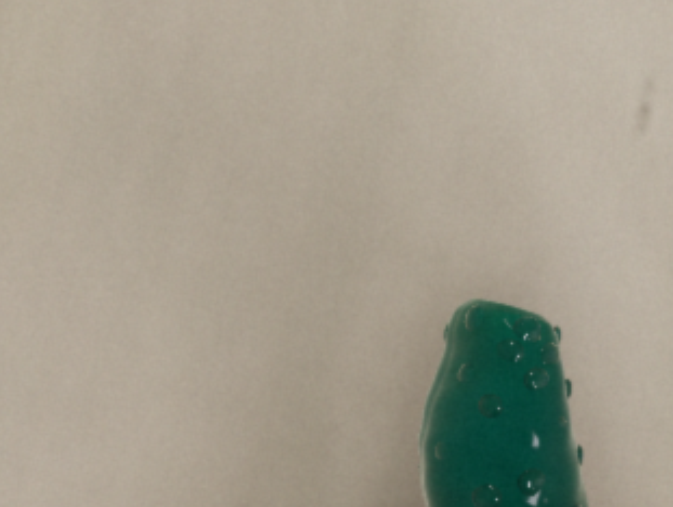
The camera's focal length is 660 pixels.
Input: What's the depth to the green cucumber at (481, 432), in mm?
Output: about 73 millimetres
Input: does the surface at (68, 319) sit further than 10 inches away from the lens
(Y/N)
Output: N
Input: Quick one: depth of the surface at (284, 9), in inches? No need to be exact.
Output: about 6 inches
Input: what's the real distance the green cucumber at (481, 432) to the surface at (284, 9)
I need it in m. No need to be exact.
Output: about 0.11 metres
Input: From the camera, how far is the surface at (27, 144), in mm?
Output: about 159 millimetres
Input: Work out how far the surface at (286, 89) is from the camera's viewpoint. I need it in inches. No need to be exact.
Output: about 6 inches
